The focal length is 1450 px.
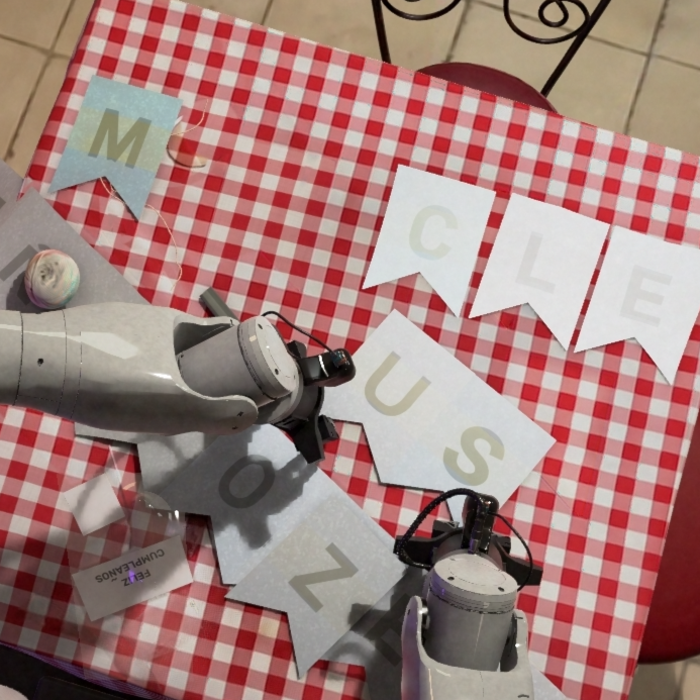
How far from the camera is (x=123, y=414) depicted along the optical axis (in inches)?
49.31

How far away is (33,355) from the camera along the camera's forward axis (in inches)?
48.02

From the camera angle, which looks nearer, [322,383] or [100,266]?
[322,383]

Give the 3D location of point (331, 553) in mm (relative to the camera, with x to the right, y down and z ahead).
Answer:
(-19, 216, 1537)

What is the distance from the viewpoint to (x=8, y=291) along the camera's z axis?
5.294 ft

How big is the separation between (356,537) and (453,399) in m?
0.186

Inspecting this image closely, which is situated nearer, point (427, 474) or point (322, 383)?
point (322, 383)

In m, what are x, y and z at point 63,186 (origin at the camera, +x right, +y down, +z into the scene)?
(-0.327, -0.186, 1.648)

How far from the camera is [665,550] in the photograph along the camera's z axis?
5.940ft

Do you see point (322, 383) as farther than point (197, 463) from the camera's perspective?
No

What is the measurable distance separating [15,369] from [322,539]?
1.480ft

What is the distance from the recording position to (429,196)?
165.0cm

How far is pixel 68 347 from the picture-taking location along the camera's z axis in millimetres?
1229

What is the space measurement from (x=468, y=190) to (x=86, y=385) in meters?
0.595

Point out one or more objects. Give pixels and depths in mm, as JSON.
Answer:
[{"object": "clear plastic packaging bag", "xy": [126, 584], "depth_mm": 1523}, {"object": "white pennant", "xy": [553, 273], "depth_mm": 1626}]

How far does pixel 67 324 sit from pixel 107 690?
1.142 metres

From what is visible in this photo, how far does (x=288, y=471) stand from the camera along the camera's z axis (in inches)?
61.47

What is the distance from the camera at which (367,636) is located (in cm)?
151.6
